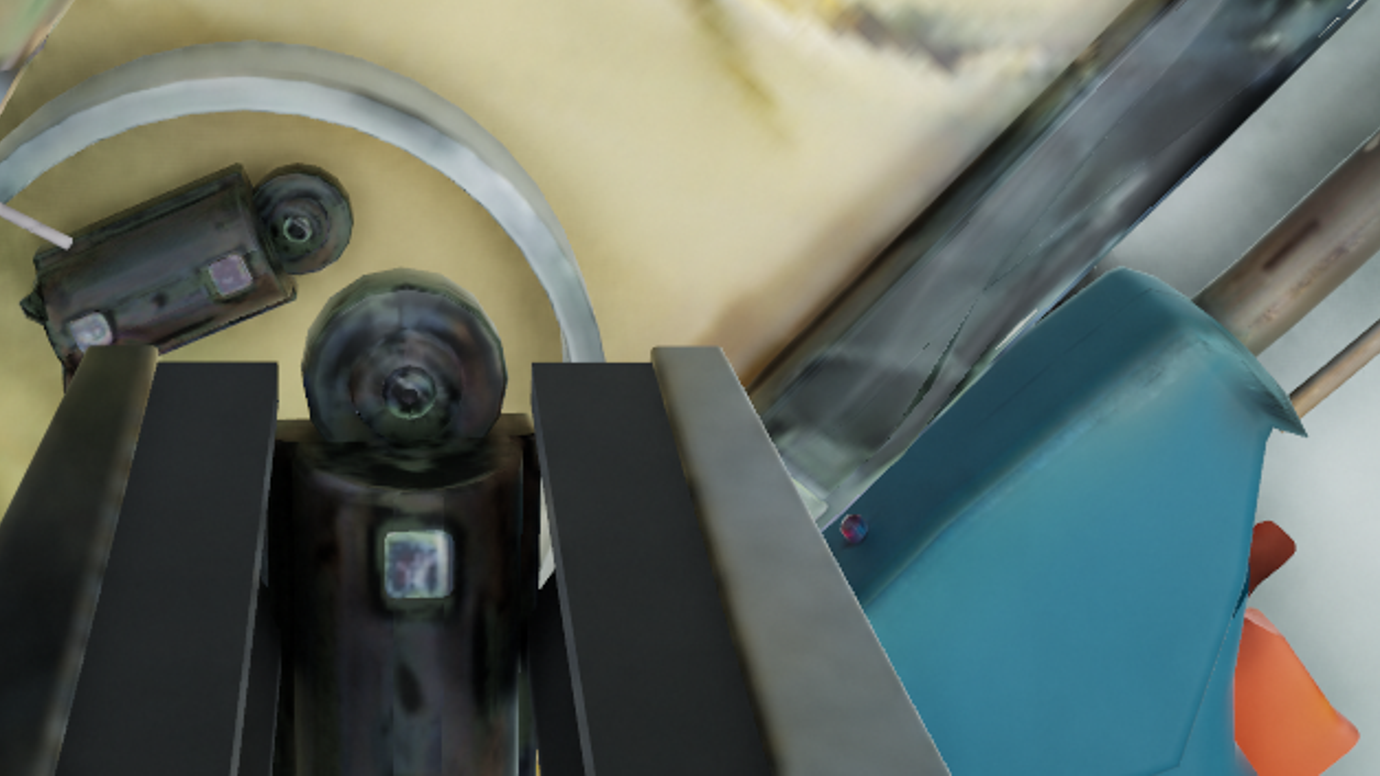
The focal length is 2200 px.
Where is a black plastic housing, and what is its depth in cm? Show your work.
Position in the image: (212, 236)
Opposite edges: (41, 325), (349, 197)
Size in the image = √((349 - 41)² + (325 - 197)²) = 334 px
Real size ≈ 3.8 cm
Distance = focal length · real size / size in the image = 2200 · 3.8 / 334 = 25.0 cm
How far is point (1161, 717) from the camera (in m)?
0.314
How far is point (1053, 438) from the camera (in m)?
0.303
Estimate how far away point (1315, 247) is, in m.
0.305
